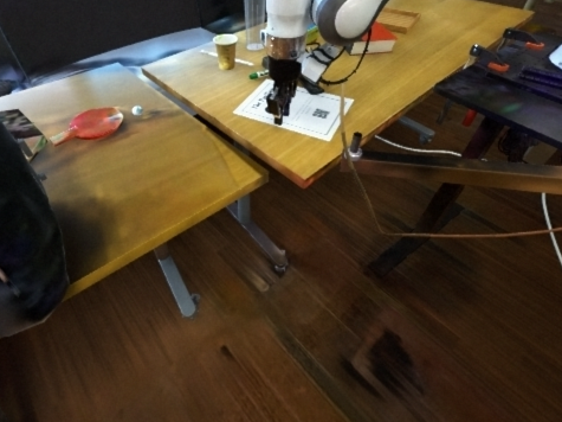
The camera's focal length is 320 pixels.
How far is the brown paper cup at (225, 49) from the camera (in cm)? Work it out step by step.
Actual size ≈ 11.6 cm
Edge pixels: (225, 34), (225, 69)
Size in the image = 69 - 34 = 35 px
Distance from the camera = focal length · actual size / size in the image = 320 · 11.6 / 35 = 106.1 cm
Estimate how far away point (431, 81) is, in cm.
98.4
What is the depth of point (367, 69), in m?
1.054
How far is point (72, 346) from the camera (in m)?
1.146
